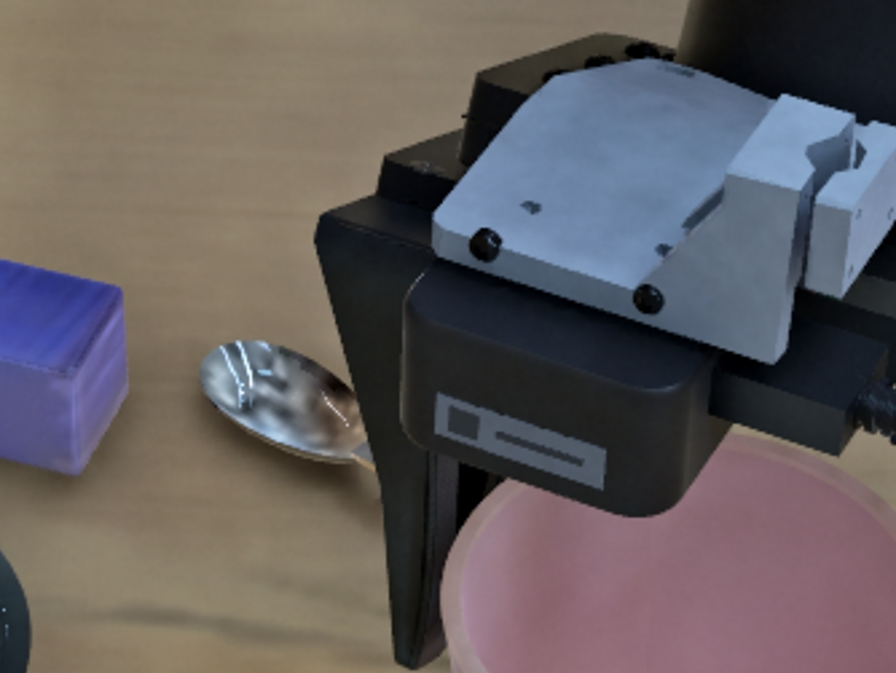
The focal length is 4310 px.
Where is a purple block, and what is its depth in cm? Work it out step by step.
Position in the image: (46, 365)
Edges: (3, 458), (49, 271)
Size in pixels = sqrt((49 - 3)^2 + (458 - 271)^2) = 193 px
True size ≈ 3.7 cm
Depth = focal length * true size / size in pixels = 4310 * 3.7 / 193 = 82.6 cm
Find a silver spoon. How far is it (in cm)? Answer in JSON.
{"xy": [301, 400], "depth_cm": 85.0}
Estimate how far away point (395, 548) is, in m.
0.682
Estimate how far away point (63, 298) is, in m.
0.833
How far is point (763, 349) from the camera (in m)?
0.567
